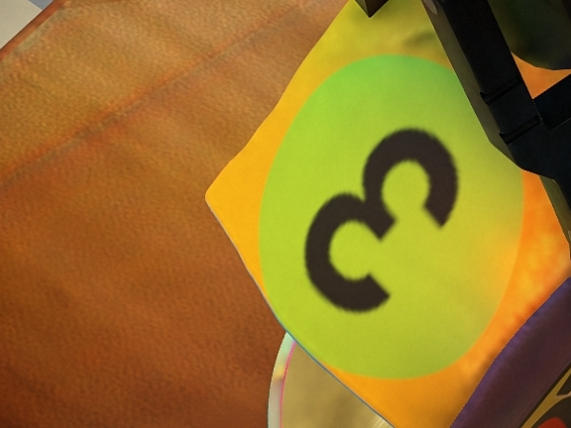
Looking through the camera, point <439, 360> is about 0.46 meters away.
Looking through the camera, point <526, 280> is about 0.45 meters away.
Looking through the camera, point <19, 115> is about 0.72 meters away.
